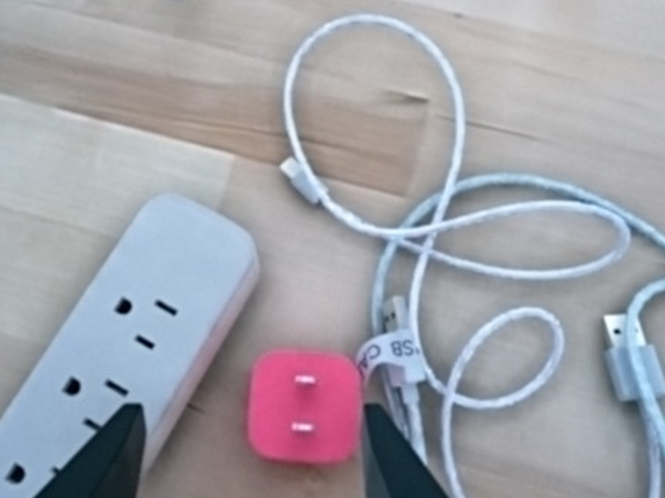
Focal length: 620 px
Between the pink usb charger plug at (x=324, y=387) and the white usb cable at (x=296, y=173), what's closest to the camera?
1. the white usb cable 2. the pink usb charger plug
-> 2. the pink usb charger plug
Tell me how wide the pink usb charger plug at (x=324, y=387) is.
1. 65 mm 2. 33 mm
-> 2. 33 mm
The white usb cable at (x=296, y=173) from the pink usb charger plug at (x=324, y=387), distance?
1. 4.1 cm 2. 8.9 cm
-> 2. 8.9 cm
